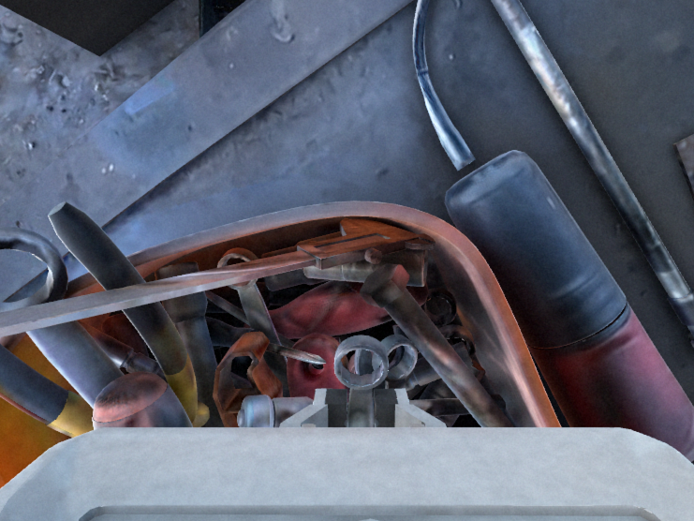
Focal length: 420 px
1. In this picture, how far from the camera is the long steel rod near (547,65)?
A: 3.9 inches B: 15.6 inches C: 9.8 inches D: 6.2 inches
C
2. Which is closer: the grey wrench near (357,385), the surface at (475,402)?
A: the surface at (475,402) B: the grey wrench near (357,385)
B
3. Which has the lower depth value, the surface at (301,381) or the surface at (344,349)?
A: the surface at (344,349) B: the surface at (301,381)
A
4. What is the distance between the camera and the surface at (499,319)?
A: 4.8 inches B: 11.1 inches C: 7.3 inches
C
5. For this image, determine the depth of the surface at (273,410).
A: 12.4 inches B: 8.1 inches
B
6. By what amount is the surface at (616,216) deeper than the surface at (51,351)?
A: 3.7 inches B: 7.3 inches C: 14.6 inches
A
